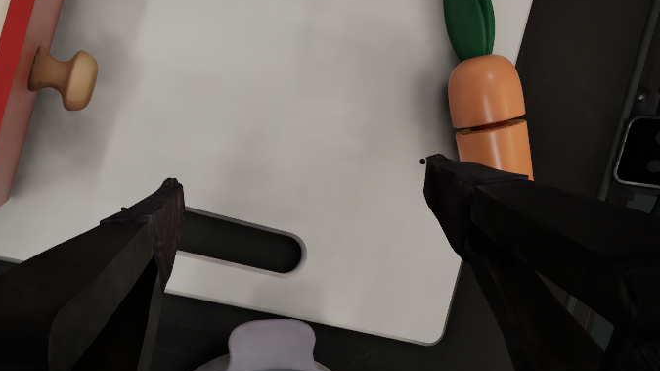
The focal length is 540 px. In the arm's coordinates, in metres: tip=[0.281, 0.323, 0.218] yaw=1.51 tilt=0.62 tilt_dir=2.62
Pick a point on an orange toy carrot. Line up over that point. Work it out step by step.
Orange toy carrot: pixel (471, 23)
Going straight down, the gripper lands at: (219, 164)
Gap right in the image ≈ 0.137 m
Gap up in the image ≈ 0.061 m
Image right, in the arm's axes = (cos(yaw), sin(yaw)) = (cos(1.51), sin(1.51)) = (0.061, 0.998)
Image up, in the arm's axes = (-sin(yaw), cos(yaw)) = (-0.998, 0.061)
Move = gap right × image right + gap up × image up = 0.137 × (0.061, 0.998) + 0.061 × (-0.998, 0.061) = (-0.053, 0.140) m
Goal = tip + move = (0.281, 0.323) + (-0.053, 0.140) = (0.228, 0.463) m
Distance to move = √((-0.053)² + 0.140²) = 0.150 m
Lined up before moving (within 0.02 m)? 0.150 ≥ 0.02, so no
